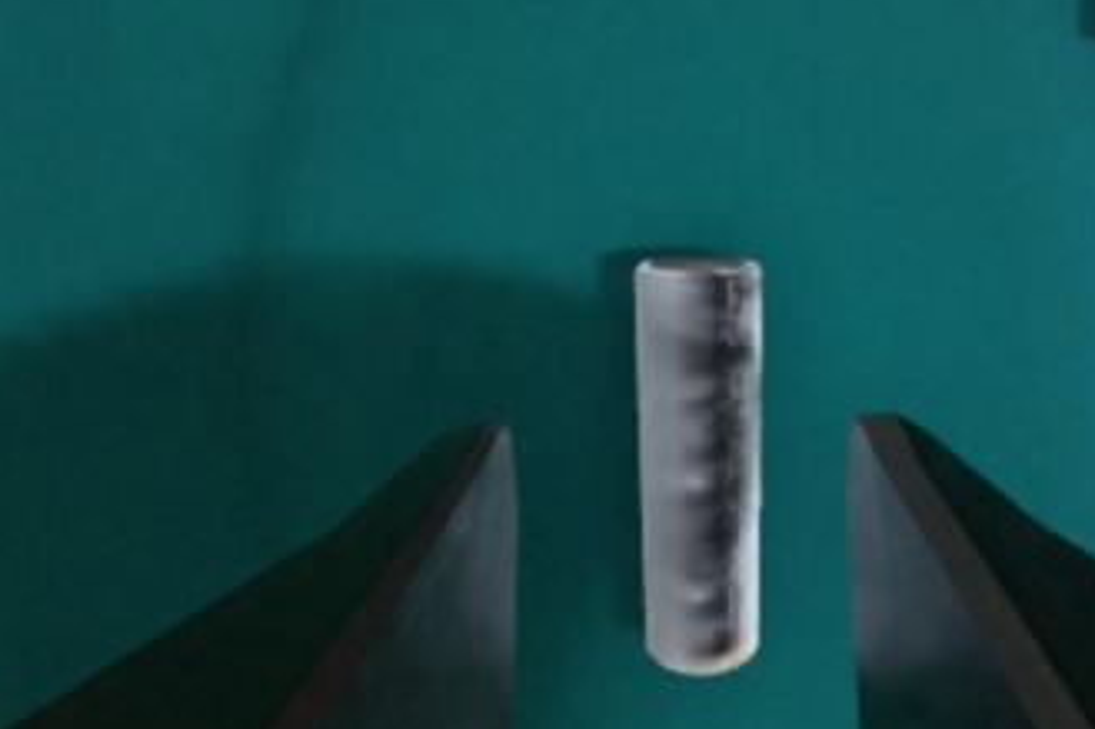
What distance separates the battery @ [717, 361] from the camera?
106 millimeters
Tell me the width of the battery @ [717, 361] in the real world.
14 millimeters
